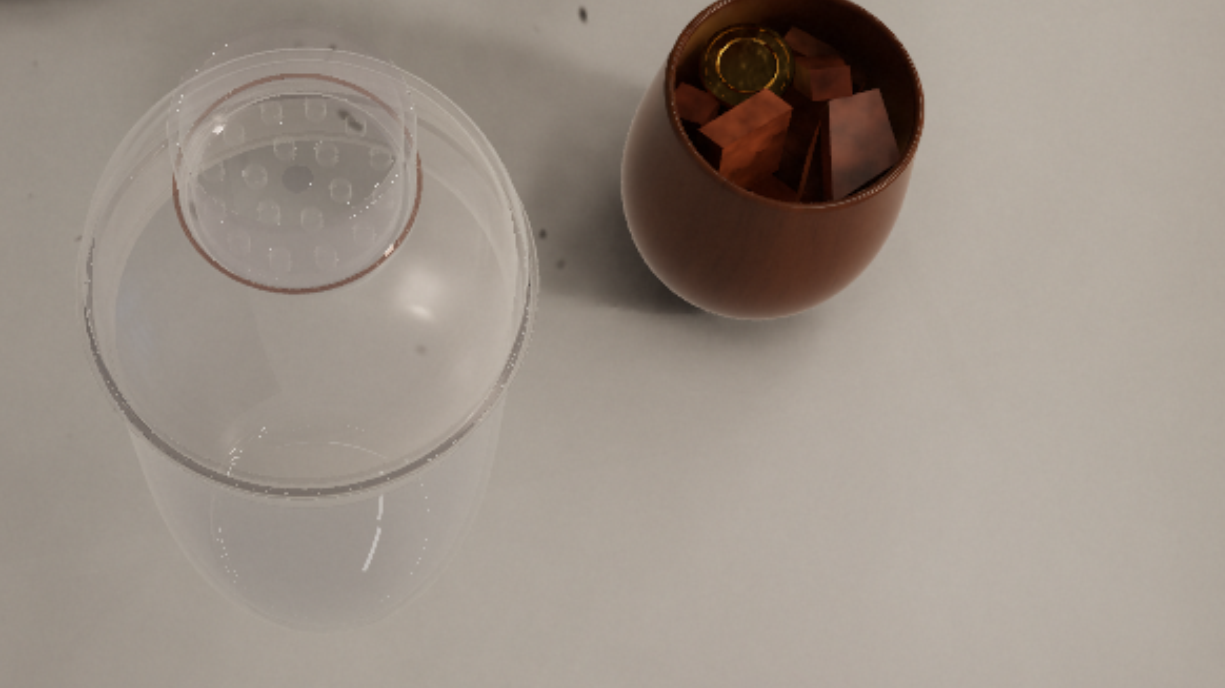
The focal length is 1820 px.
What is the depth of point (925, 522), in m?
0.49
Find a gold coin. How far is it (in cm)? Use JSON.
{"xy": [723, 74], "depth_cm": 47.6}
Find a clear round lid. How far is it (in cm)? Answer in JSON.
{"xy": [243, 394], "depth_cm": 30.7}
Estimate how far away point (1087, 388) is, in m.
0.51
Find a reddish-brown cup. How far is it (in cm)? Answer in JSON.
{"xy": [701, 264], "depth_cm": 47.2}
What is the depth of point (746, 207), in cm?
44.6
